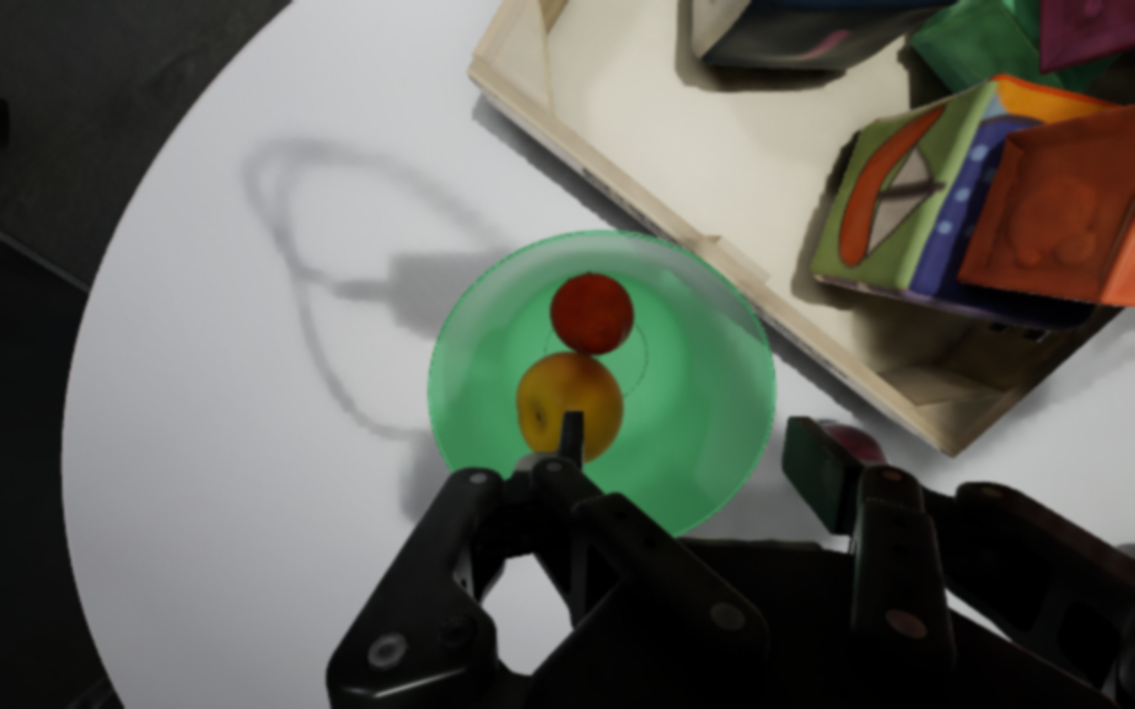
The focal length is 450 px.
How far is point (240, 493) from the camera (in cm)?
31.9
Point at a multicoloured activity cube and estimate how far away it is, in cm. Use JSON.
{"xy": [885, 206], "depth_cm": 19.6}
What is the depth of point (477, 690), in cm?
6.7
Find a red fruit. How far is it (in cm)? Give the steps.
Pixel: (603, 312)
Endpoints: (562, 284), (622, 344)
Apparent span = sqrt((622 - 562)^2 + (344 - 284)^2) = 85 px
Physical span ≈ 4.5 cm
Depth = focal length * physical span / apparent span = 450 * 4.5 / 85 = 23.8 cm
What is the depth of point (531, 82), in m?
0.192
